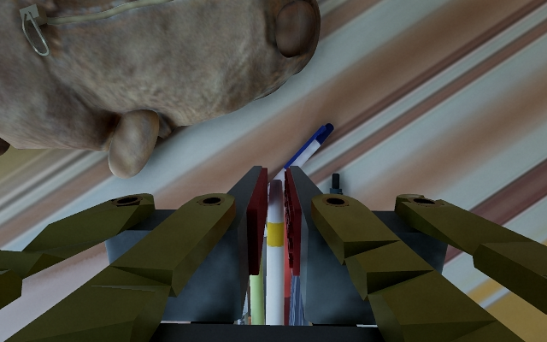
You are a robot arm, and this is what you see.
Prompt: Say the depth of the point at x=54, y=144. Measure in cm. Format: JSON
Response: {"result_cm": 13.4}

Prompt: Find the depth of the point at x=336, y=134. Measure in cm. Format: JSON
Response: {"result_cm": 16.7}

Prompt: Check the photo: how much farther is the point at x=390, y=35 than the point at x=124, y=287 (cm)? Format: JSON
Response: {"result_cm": 14.9}

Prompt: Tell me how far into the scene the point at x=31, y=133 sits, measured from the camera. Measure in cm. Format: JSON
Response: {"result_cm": 12.4}

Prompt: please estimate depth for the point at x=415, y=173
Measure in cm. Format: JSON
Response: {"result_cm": 16.3}

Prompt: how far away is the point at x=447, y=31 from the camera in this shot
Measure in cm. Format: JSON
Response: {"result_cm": 17.0}

